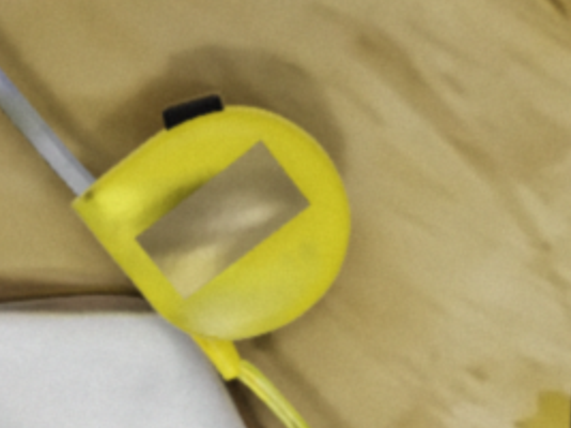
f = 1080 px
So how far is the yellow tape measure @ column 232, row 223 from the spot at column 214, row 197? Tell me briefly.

roughly 0.3 inches

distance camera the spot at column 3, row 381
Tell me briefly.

Close to 11.3 inches.

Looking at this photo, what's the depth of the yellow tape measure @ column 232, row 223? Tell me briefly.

10.5 inches.

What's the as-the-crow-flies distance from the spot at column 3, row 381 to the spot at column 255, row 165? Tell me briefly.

It's about 3.6 inches.

